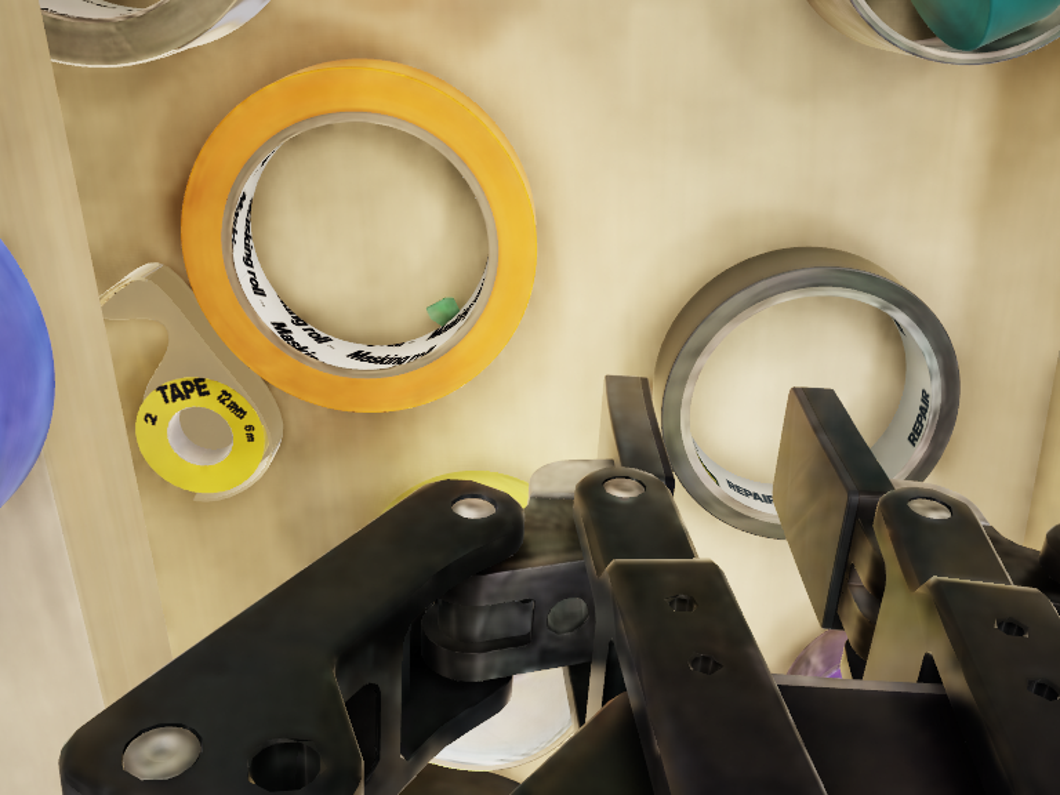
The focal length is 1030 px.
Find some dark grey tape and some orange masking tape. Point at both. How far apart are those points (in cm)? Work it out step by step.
Dark grey tape: at (723, 308), depth ≈ 31.3 cm
Orange masking tape: at (398, 384), depth ≈ 32.4 cm
Offset across the image ≈ 10.3 cm
Depth offset = 32.4 - 31.3 = 1.1 cm
Straight-line distance = √(offset across the image² + depth offset²) = √(10.3² + 1.1²) = 10.4 cm
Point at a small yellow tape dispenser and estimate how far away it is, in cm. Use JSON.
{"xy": [203, 391], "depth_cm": 33.6}
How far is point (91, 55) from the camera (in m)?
0.264
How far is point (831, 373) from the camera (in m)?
0.349
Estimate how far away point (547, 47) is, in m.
0.308
